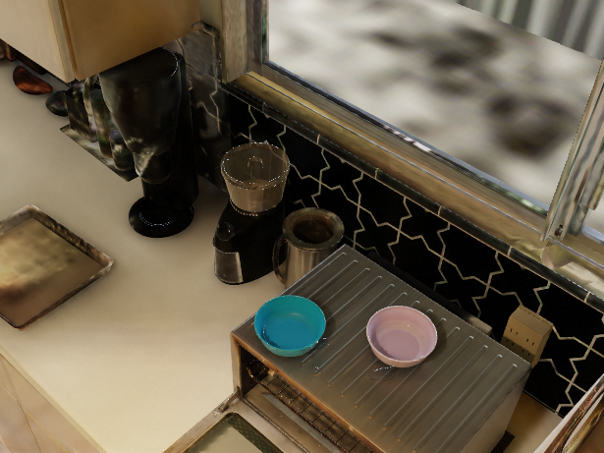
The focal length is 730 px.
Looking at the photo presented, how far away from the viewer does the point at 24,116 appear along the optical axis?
2.074 metres

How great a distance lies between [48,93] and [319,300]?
1.272 m

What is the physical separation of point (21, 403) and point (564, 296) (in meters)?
1.204

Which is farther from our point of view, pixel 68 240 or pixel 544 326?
pixel 68 240

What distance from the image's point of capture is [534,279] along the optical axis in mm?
1268

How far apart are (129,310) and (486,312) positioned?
0.752m

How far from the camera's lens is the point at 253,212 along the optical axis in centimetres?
154.8

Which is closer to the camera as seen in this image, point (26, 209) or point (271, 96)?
point (271, 96)

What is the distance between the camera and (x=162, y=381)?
1444 millimetres

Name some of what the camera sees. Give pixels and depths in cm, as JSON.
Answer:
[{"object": "coffee maker", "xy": [164, 103], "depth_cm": 150.2}, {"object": "coffee grinder", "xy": [267, 164], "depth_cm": 153.7}, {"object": "pink bowl", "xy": [416, 339], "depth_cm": 120.5}, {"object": "turquoise bowl", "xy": [287, 323], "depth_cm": 122.4}, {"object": "baking tray", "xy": [36, 258], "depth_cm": 167.8}]

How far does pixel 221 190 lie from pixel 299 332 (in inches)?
29.13

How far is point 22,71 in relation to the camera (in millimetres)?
2214

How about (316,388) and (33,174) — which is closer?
(316,388)

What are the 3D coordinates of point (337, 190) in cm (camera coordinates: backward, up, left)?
(-154.0, 7.7, -7.6)

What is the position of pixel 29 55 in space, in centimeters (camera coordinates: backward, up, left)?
(-146.2, 33.0, 52.6)

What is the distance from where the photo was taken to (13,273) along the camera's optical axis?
1643 millimetres

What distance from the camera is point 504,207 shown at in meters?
1.324

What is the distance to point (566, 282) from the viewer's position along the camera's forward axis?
121.7 cm
